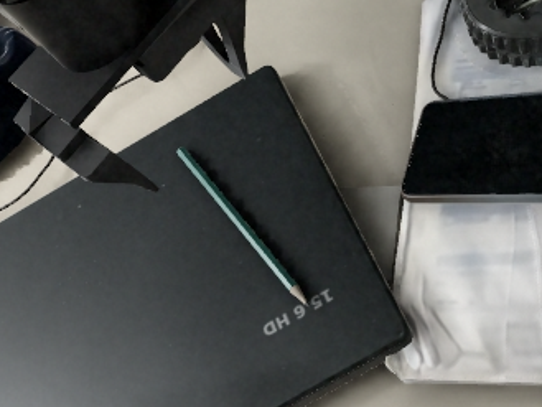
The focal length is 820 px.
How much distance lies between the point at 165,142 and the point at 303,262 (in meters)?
0.168

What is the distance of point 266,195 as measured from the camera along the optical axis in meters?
0.582

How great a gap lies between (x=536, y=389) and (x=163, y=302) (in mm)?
255

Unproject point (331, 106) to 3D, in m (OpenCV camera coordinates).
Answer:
(0.047, -0.074, 0.623)

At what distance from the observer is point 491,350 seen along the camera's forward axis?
482 millimetres

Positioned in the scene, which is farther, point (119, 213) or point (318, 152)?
point (119, 213)

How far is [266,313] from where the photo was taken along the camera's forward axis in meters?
0.539

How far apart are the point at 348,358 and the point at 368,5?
0.982 ft

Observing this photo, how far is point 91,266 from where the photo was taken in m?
0.616

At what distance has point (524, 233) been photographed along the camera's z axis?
50.6 centimetres

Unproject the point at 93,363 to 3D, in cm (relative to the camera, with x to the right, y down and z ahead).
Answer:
(-12.1, 11.0, 57.6)

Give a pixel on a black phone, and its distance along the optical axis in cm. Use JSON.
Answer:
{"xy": [475, 137], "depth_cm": 52.8}

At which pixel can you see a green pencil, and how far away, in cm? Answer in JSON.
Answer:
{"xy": [280, 276], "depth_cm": 53.9}

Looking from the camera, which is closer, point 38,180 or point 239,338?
point 239,338

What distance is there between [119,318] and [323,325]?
0.154 m

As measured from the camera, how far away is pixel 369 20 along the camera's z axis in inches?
25.46

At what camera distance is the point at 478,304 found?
0.498 meters

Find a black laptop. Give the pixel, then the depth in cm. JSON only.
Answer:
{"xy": [132, 305], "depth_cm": 58.5}

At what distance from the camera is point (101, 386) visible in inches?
22.23

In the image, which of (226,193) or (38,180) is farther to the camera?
(38,180)
